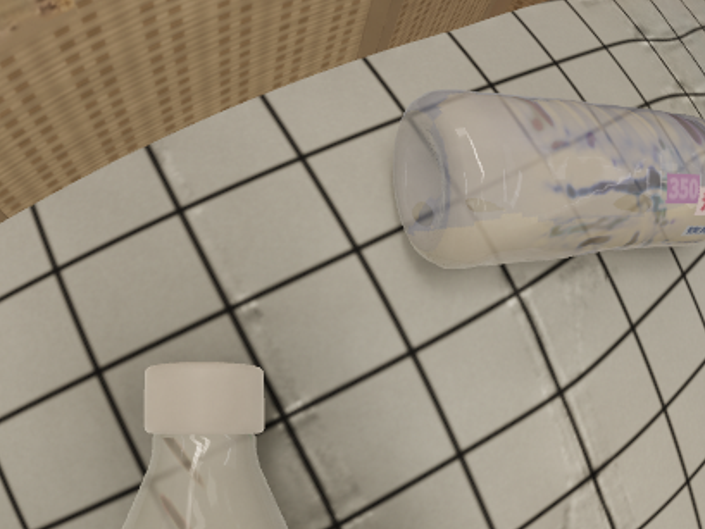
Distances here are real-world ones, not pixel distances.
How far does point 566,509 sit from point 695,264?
0.137m

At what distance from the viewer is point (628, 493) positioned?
6.78 inches

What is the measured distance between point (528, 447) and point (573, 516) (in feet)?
0.117

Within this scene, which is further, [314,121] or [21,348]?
[314,121]

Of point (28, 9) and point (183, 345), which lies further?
point (28, 9)

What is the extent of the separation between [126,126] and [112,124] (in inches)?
0.76

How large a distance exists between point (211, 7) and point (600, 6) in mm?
317

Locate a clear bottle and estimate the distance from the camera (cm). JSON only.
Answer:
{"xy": [211, 510], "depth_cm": 9.8}

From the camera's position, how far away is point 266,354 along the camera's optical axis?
6.25 inches

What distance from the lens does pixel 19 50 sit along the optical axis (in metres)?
0.299

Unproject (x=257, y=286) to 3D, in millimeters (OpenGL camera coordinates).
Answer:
(-31, -7, -165)

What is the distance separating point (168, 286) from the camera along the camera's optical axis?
0.159 m

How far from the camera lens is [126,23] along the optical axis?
354 millimetres

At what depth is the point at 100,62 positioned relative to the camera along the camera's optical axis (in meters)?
0.373

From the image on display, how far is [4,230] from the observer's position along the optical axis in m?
0.152

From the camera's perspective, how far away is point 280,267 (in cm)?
16.9

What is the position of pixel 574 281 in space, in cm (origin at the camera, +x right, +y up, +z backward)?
(9.1, -0.5, -19.3)

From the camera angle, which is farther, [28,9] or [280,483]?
[28,9]
